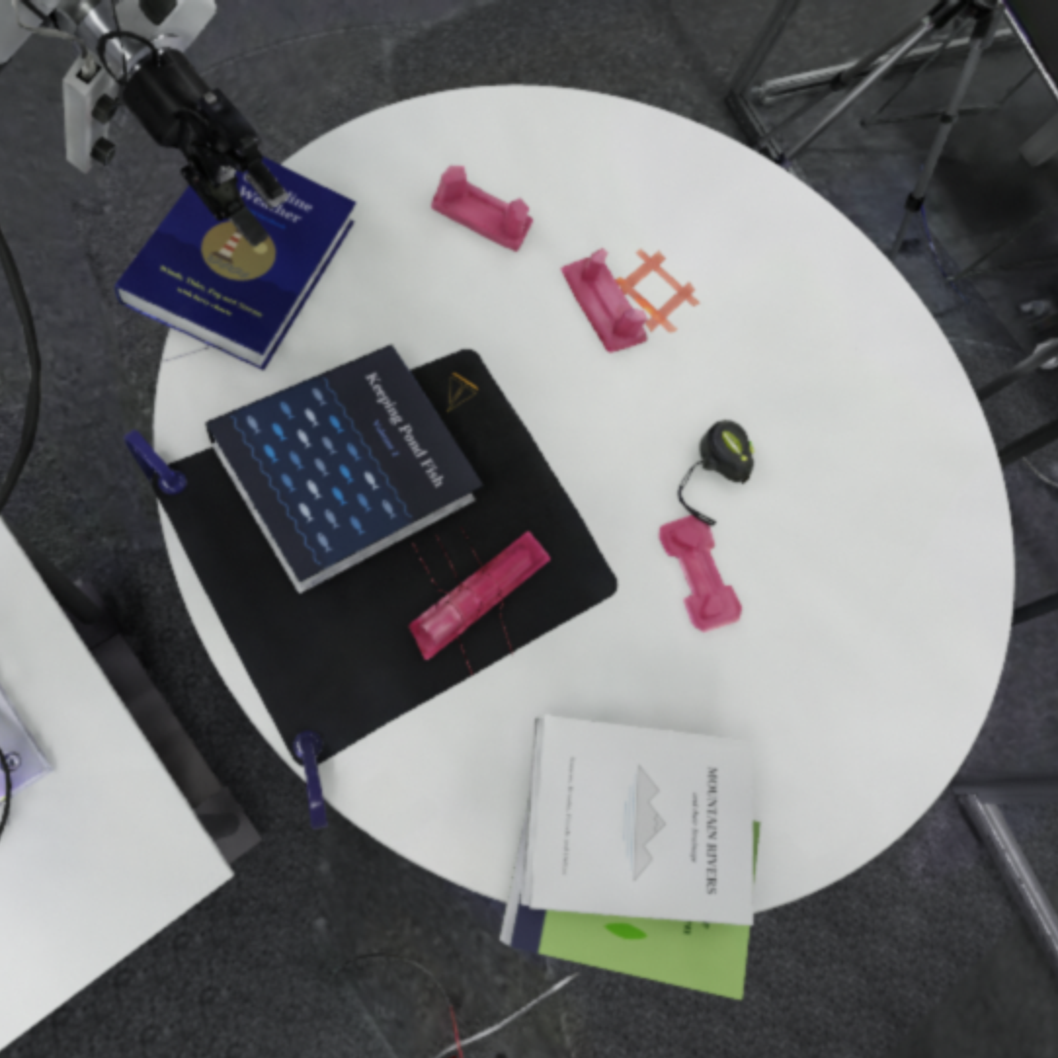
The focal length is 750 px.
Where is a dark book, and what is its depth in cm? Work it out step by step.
Pixel: (317, 438)
Endpoints: (249, 509), (435, 411)
Apparent span = sqrt((435 - 249)^2 + (509 - 411)^2) = 210 px
True span ≈ 24.0 cm
Distance from the camera = focal length * true span / apparent span = 750 * 24.0 / 210 = 85.7 cm
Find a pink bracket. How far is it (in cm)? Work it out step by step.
Pixel: (479, 211)
Endpoints: (439, 183), (528, 231)
Apparent span = sqrt((528 - 439)^2 + (231 - 183)^2) = 101 px
True span ≈ 13.6 cm
Distance from the camera = focal length * true span / apparent span = 750 * 13.6 / 101 = 101.0 cm
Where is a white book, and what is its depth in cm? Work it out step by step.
Pixel: (604, 787)
Endpoints: (527, 811), (751, 828)
Apparent span = sqrt((751 - 527)^2 + (828 - 811)^2) = 225 px
True span ≈ 23.7 cm
Distance from the camera = focal length * true span / apparent span = 750 * 23.7 / 225 = 79.0 cm
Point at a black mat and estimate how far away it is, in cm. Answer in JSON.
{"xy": [362, 664], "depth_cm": 82.1}
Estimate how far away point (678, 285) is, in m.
1.098
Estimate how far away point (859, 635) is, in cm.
98.8
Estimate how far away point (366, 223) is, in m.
1.002
